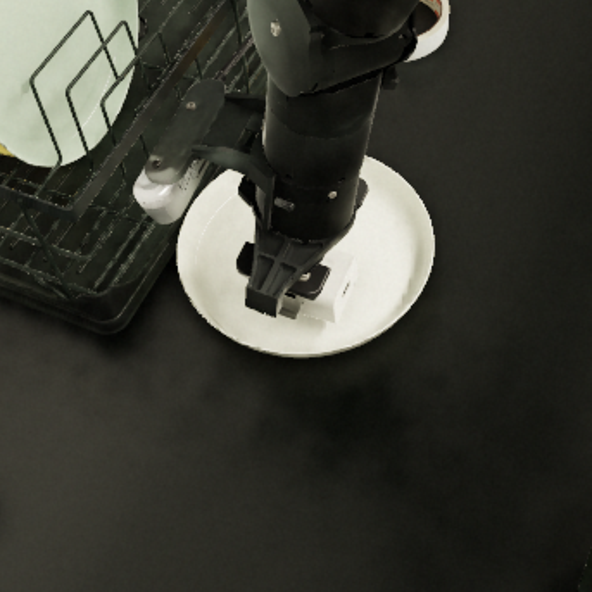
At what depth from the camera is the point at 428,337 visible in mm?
638

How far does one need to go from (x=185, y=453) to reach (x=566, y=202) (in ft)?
1.113

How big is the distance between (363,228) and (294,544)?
24.6cm

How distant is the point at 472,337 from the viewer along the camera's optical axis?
0.636m

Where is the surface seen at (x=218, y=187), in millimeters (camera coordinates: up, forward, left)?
(81, 706, 58)

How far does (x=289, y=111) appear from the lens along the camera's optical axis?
1.523 ft

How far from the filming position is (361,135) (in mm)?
483

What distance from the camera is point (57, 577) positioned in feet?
1.853

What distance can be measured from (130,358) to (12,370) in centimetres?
8.2

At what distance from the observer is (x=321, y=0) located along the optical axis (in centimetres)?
38.9

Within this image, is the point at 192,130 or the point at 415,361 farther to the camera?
the point at 415,361

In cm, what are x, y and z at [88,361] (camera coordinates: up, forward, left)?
(-4.7, 64.9, 14.4)

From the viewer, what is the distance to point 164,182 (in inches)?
20.46

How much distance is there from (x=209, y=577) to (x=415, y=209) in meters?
0.302

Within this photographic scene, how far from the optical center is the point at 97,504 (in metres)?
0.589
